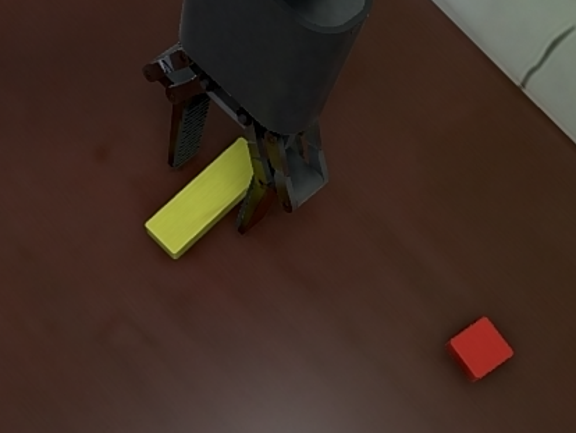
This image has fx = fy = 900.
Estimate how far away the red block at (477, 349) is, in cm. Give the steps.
True size: about 3.2 cm
Edge pixels: (457, 364), (500, 334)
Apparent size = sqrt((500 - 457)^2 + (364 - 334)^2) = 52 px
Depth = focal length * true size / apparent size = 900 * 3.2 / 52 = 55.4 cm
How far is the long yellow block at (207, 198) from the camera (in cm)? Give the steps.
True size: about 3.0 cm
Edge pixels: (192, 182), (222, 215)
Apparent size = sqrt((222 - 192)^2 + (215 - 182)^2) = 45 px
Depth = focal length * true size / apparent size = 900 * 3.0 / 45 = 60.0 cm
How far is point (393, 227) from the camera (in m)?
0.598
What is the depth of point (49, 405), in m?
0.572
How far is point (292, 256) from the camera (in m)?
0.593
